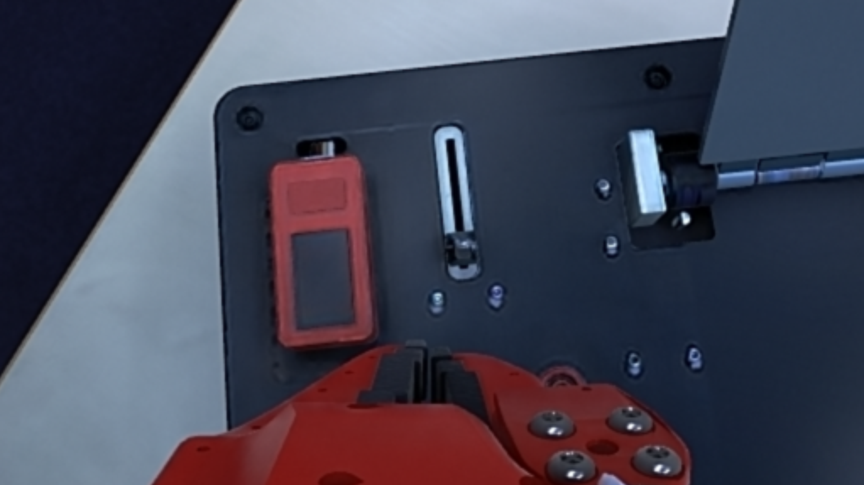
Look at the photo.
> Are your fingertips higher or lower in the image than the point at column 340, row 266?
lower
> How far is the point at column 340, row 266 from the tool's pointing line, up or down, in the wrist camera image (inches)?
up 0.4
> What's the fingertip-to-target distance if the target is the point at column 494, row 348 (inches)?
1.5
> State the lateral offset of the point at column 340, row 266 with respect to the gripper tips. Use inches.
left 1.6
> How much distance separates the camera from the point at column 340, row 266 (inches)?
8.4
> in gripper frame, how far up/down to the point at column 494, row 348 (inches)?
down 0.5
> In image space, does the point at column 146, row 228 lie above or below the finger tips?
above
